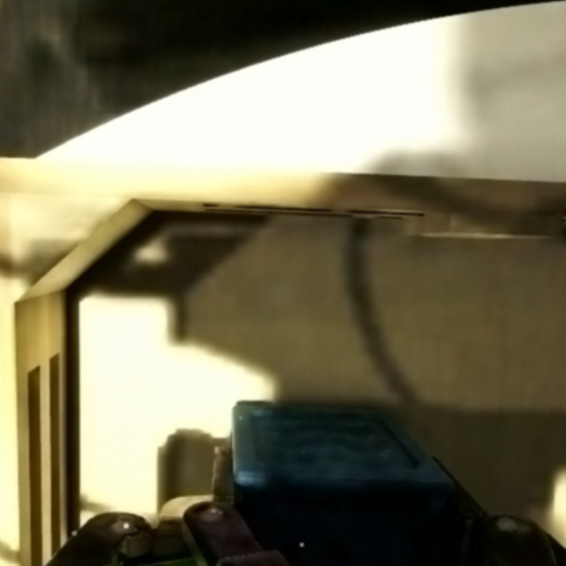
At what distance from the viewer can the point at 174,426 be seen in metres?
0.189

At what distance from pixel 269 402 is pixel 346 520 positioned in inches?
2.62

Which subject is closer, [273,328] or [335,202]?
[335,202]

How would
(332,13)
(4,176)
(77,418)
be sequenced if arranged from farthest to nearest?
(332,13) > (77,418) > (4,176)

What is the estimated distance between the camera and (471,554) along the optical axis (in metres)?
0.123

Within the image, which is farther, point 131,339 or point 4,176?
point 131,339

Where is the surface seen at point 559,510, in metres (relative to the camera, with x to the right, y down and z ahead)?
(0.103, 0.086, 0.208)

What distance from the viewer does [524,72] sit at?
0.202m

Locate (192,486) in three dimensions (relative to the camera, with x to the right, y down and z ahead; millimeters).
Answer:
(-34, 76, 191)

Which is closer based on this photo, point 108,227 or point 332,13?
point 108,227

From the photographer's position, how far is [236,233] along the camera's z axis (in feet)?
0.614

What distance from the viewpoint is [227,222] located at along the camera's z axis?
18.7 centimetres

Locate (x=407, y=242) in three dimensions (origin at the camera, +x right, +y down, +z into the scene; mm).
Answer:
(42, -13, 194)

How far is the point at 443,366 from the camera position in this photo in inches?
7.83

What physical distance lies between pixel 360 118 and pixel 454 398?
10.5 cm

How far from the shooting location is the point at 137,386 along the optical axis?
0.612 feet

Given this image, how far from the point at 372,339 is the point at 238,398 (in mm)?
52

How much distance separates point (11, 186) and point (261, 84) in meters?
0.095

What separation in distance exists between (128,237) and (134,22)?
816mm

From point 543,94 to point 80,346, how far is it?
0.183m

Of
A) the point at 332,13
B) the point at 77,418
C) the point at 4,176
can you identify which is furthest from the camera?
the point at 332,13

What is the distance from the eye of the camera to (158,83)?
883 mm

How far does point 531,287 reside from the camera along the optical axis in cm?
20.0
